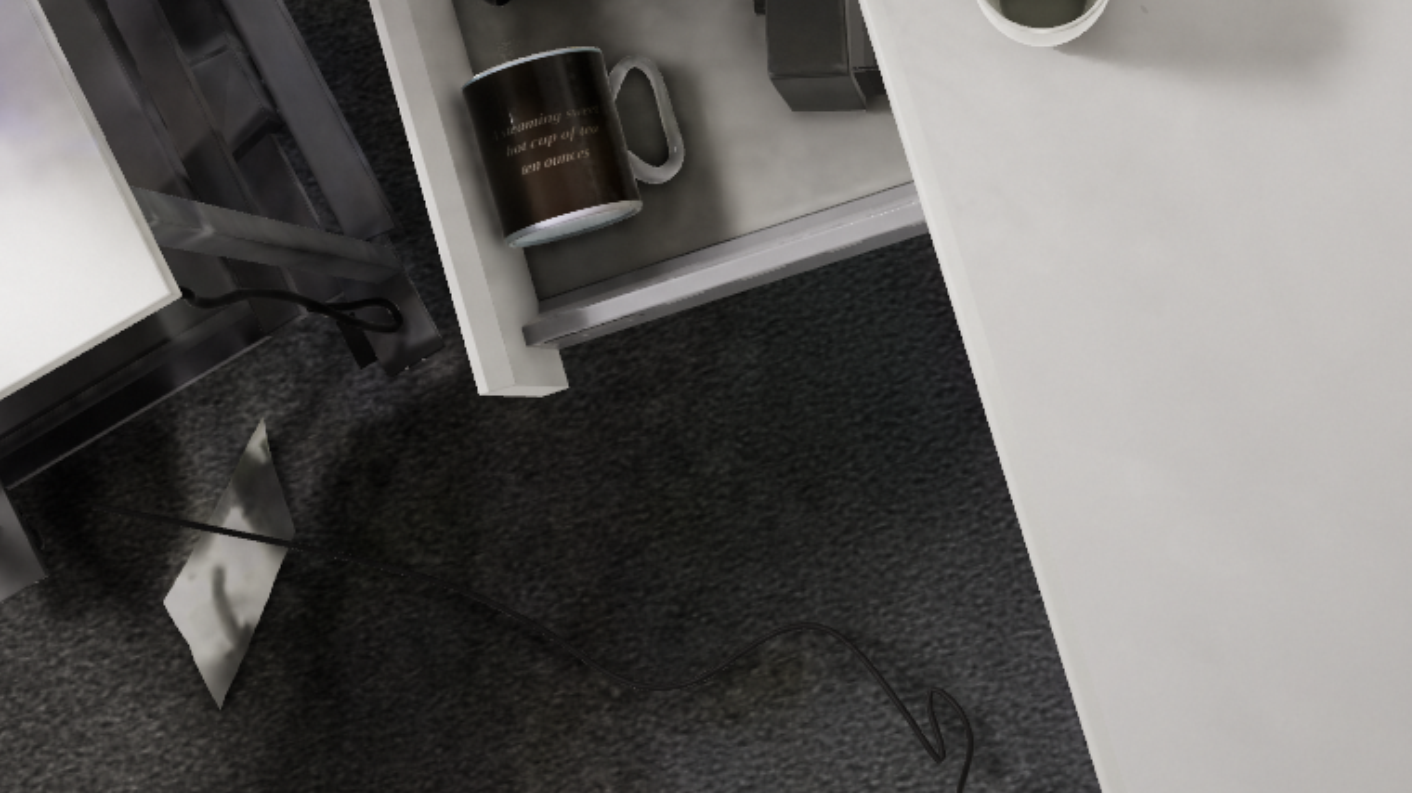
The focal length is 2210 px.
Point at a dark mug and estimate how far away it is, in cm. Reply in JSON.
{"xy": [571, 155], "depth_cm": 130.5}
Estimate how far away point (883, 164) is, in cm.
136.6
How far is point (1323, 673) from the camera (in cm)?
110.7
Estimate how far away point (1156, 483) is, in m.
1.130
